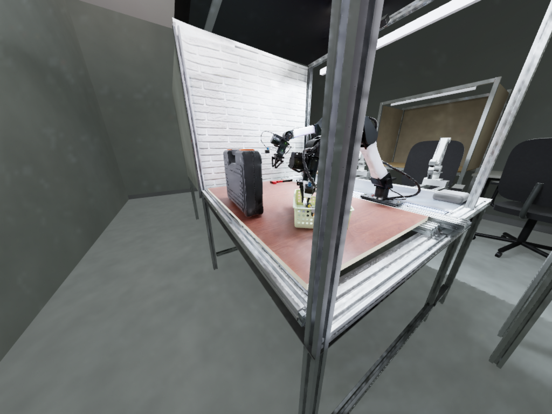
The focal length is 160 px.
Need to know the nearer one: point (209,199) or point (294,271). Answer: point (294,271)
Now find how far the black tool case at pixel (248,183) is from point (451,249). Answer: 1125 mm
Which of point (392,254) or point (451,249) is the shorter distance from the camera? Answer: point (392,254)
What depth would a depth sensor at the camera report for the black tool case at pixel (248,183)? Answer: 652 mm
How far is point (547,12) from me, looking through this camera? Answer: 560 mm
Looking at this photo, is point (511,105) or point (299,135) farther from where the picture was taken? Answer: point (299,135)
